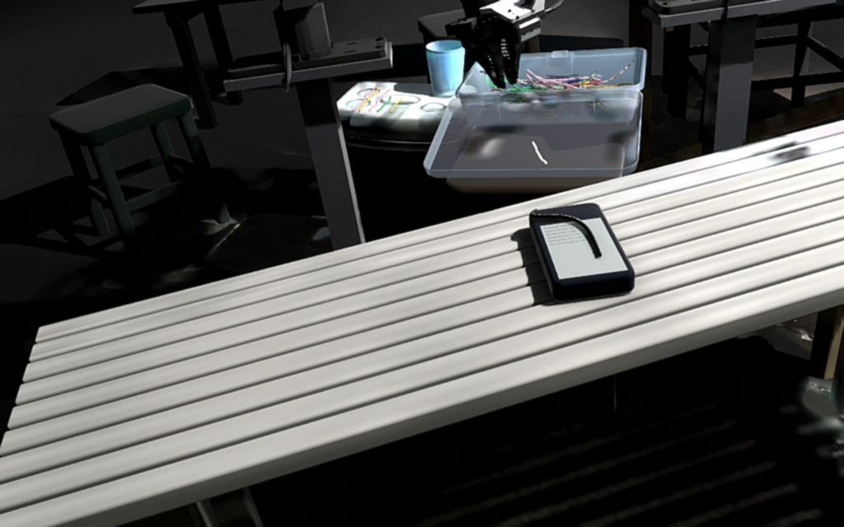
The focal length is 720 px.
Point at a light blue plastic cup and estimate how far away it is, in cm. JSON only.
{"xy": [446, 62], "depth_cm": 132.2}
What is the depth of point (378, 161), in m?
1.33
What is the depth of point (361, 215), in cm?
142.5
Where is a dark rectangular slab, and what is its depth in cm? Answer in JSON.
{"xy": [596, 257], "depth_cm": 65.7}
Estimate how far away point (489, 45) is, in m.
0.91
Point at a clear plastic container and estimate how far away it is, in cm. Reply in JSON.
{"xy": [559, 119], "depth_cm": 101.1}
